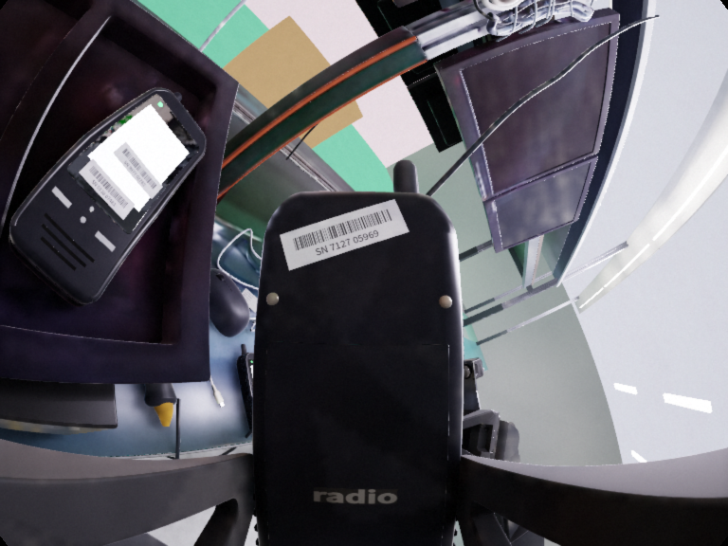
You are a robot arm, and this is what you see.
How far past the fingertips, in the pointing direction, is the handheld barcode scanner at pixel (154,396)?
20.7 centimeters
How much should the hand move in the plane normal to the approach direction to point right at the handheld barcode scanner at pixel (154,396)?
22.9 centimeters to the left and 6.5 centimeters down
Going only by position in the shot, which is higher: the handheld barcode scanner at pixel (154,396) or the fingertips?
the handheld barcode scanner at pixel (154,396)
